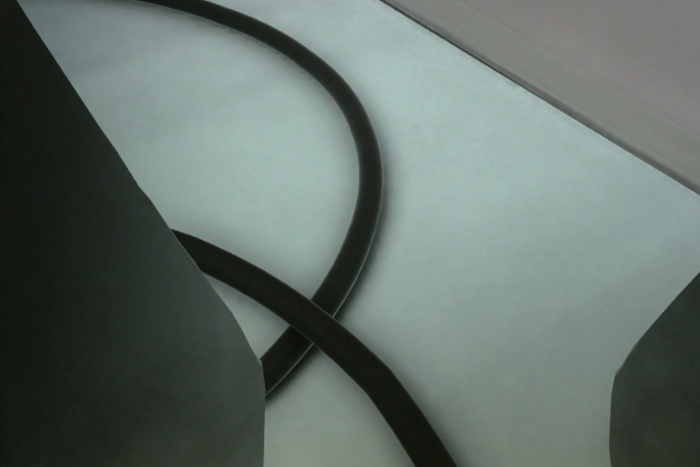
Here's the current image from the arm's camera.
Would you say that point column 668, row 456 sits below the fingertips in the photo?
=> Yes.
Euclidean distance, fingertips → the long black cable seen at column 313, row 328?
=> 7.0 cm.
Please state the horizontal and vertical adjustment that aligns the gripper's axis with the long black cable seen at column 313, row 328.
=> Left 2.1 cm, down 2.5 cm.
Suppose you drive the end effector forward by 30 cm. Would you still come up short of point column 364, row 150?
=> No.
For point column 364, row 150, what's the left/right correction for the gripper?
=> Left 1.5 cm.
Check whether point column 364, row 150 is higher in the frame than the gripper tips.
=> Yes.
